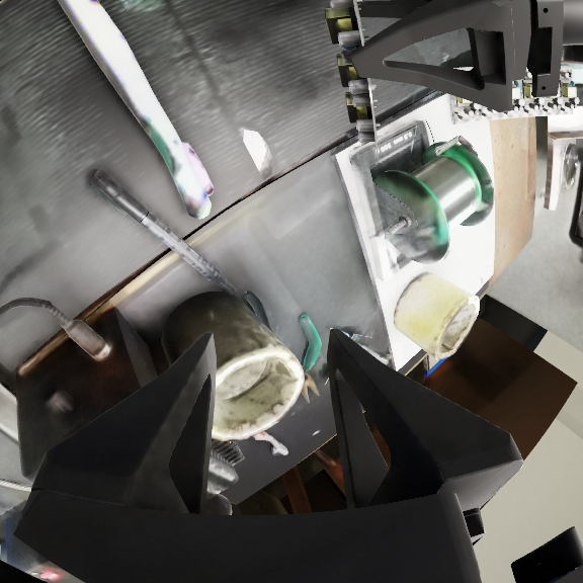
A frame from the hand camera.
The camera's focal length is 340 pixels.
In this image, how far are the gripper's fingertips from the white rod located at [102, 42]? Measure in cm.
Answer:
20.5
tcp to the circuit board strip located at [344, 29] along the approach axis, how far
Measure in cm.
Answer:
9.4
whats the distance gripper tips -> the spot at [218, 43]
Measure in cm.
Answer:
21.8
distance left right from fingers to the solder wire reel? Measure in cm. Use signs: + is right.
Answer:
+12.1
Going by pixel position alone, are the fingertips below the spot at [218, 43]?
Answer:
yes
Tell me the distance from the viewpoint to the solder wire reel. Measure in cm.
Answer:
25.9
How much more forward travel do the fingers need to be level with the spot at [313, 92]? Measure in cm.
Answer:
20.9
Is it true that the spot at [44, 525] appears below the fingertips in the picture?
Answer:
yes
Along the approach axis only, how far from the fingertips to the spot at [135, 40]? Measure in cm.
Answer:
15.0
